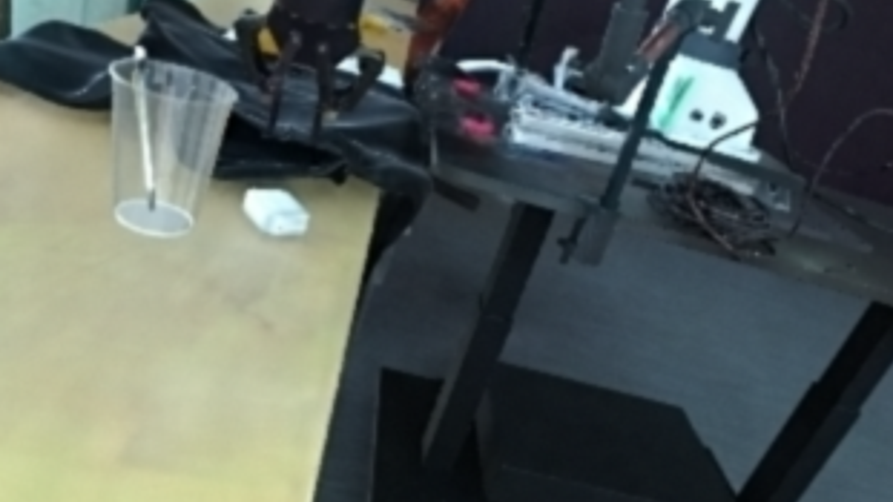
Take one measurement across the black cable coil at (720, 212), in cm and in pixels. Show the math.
True size ≈ 14.1 cm
Edges: (663, 184), (766, 235)
Size in pixels = √((766 - 663)² + (235 - 184)²) = 115 px
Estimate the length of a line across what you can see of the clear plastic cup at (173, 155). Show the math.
True size ≈ 13.7 cm
Edges: (173, 63), (173, 237)
Size in pixels = 237 - 63 = 174 px
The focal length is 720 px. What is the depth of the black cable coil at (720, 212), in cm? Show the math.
Distance = focal length · true size / size in pixels = 720 · 14.1 / 115 = 88.3 cm
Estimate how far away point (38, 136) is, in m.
0.656
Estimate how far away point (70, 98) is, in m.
0.714
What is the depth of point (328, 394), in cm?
44.9
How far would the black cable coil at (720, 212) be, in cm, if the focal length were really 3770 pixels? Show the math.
Distance = focal length · true size / size in pixels = 3770 · 14.1 / 115 = 462.2 cm
